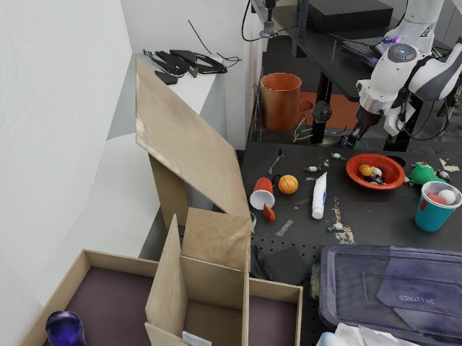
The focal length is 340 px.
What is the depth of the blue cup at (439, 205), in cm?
93.7
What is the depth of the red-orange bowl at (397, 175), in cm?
105.0
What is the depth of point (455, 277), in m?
0.681
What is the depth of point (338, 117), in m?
2.818
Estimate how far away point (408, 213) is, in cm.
99.5
